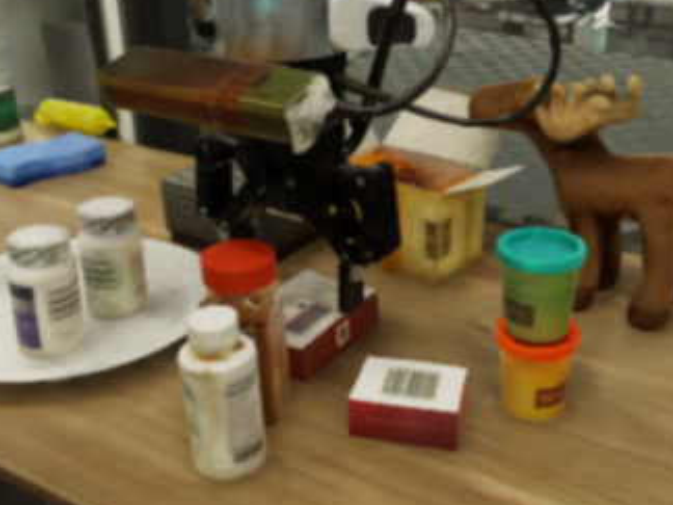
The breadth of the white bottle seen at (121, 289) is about 43 millimetres.
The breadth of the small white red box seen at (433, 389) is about 68 millimetres.
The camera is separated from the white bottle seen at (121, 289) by 632 millimetres.
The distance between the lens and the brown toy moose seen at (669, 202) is 591 millimetres.
